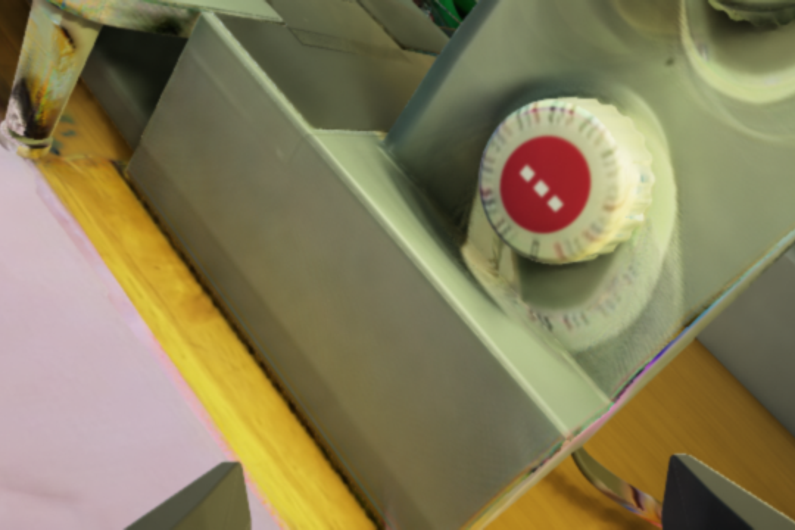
How far to the side of the end effector does the pink sheet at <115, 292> lie? (Unit: centimetres)
12.8 left
What planar move lines the claw up with the surface at <121, 64>, no forward motion? (Unit: centimetres)
15.8 left, then 2.9 up
Am I, at my fingertips, closer than 16cm to the surface at <25, 108>? (yes/no)
No.
